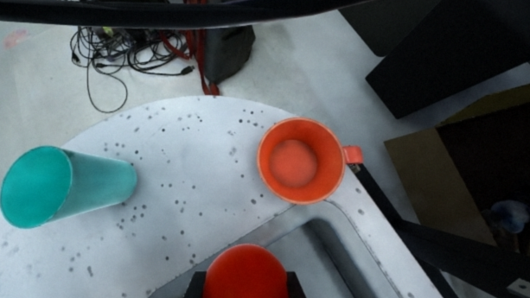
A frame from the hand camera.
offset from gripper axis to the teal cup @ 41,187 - 15 cm left, 4 cm up
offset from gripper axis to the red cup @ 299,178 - 4 cm right, 5 cm up
